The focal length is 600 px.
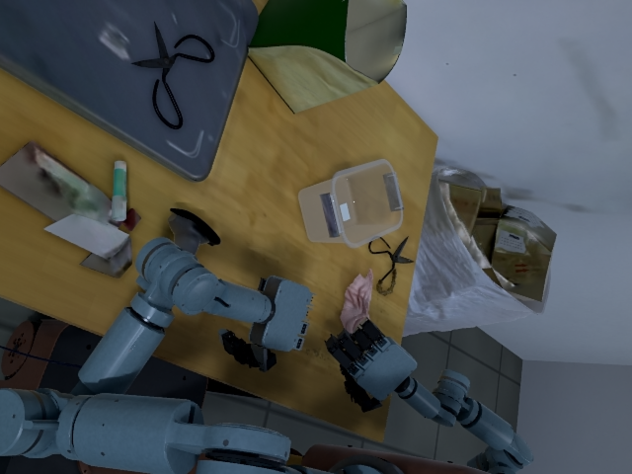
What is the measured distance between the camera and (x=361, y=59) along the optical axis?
1.314 meters

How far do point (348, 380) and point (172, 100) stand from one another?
64.4 cm

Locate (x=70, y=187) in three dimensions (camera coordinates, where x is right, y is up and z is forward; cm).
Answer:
(-38.7, 7.9, 94.0)

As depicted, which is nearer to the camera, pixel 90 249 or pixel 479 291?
pixel 90 249

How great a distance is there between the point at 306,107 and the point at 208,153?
289 millimetres

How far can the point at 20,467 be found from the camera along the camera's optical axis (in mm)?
1287

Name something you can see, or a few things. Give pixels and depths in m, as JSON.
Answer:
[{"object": "handheld scanner", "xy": [188, 232], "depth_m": 1.036}, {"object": "clear plastic container", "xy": [350, 216], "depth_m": 1.476}, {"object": "large gray tray", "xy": [45, 53], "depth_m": 0.920}, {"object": "folded paper", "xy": [73, 229], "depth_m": 0.936}, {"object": "flat rectangular slab", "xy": [35, 187], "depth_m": 0.898}, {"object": "large brown parcel", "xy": [514, 272], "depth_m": 1.834}]

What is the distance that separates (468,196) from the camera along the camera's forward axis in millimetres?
1857

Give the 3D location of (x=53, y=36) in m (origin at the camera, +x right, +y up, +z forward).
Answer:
(-0.410, 0.314, 0.932)

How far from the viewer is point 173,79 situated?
109.6cm

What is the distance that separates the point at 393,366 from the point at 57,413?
65.1 cm

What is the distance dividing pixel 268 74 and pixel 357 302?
1.837 ft

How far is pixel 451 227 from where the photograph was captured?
70.08 inches

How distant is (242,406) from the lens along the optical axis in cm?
212.7

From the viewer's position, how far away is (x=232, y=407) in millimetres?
2094

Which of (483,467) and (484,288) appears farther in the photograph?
(484,288)

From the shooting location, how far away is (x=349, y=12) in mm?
1337

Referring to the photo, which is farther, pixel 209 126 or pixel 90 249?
pixel 209 126
